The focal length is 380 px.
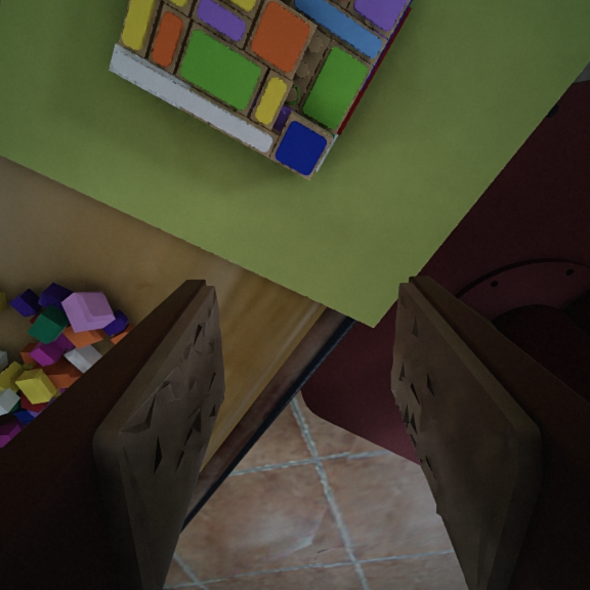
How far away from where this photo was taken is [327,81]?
4.77 inches

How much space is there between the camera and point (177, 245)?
17.7 cm

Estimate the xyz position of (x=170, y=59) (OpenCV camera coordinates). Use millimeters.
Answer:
(-37, -70, 110)

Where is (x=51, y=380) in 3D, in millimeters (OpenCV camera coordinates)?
(-129, 45, 202)

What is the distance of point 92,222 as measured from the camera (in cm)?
17.2

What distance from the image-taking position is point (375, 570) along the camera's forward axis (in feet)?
4.574

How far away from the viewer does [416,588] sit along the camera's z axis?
4.833 ft

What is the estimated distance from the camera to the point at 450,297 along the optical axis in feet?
0.186

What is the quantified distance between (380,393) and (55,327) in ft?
1.583

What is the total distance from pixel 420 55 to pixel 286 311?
4.90 inches

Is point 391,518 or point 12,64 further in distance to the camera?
point 391,518

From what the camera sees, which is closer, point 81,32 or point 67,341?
point 81,32

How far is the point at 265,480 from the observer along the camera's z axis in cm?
110.5

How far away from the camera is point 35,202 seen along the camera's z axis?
0.167 meters

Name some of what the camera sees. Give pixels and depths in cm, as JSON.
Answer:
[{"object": "light purple brick", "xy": [90, 312], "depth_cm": 17.5}, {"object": "green brick", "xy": [50, 326], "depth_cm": 17.8}, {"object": "magenta brick", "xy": [48, 355], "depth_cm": 19.3}, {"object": "light grey brick", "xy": [6, 397], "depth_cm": 19.1}]

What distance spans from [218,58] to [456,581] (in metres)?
1.869

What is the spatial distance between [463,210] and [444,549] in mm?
1532

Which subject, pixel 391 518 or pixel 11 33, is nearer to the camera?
pixel 11 33
